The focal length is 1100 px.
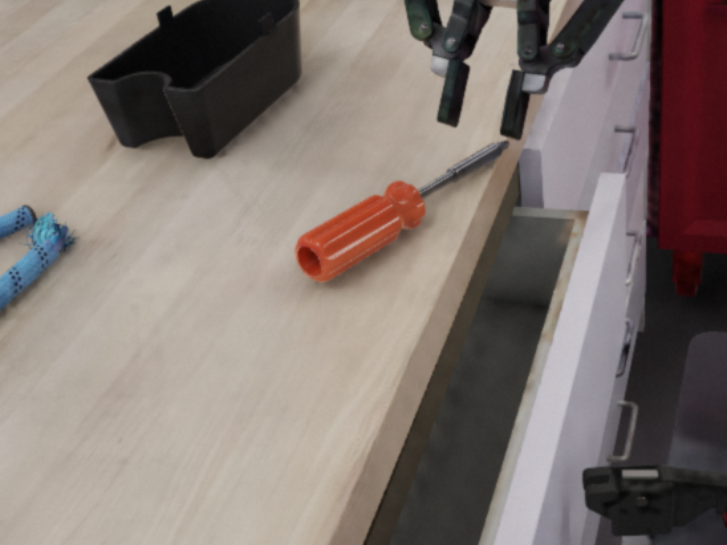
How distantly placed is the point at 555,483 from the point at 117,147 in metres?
0.414

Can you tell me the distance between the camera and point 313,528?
481 millimetres

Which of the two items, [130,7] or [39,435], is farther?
[130,7]

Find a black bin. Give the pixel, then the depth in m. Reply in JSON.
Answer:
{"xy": [208, 48], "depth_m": 0.874}

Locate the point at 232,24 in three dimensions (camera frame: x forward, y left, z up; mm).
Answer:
(879, 105, 199)

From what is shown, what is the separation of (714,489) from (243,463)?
25.8 cm

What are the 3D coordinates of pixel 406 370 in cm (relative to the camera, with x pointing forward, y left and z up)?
(55.8, -2.2, -5.0)

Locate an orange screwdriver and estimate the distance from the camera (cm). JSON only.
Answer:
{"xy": [377, 226], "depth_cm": 62.8}

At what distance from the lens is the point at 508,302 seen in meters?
0.845

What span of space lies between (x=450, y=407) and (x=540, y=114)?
0.247 m

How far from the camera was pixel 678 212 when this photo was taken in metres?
1.754

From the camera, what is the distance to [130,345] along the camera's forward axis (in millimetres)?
606

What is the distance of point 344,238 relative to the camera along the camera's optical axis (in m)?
0.610

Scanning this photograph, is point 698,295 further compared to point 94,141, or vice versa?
point 698,295

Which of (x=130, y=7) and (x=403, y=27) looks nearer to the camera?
(x=403, y=27)

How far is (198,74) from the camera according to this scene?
0.866 m

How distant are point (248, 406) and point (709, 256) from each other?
1624 millimetres

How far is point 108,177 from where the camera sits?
2.520ft

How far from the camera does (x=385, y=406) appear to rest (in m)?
0.538
